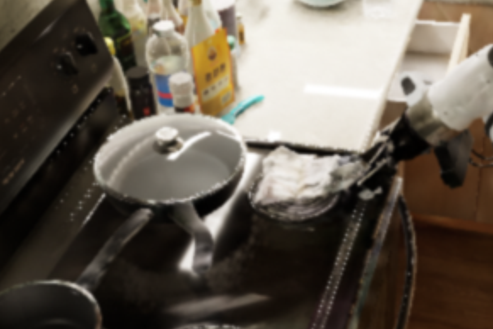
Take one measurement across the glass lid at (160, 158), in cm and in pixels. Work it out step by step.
True size ≈ 27.0 cm
Edge pixels: (95, 158), (245, 158)
Size in the image = 245 - 95 = 150 px
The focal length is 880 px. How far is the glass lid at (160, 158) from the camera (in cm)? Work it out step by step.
Distance from the camera = focal length × true size / size in the image = 880 × 27.0 / 150 = 158.4 cm
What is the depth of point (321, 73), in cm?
196.9
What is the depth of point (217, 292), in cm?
139.9
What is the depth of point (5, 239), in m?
1.455
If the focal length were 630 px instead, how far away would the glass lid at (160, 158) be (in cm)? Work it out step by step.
Distance from the camera = focal length × true size / size in the image = 630 × 27.0 / 150 = 113.4 cm
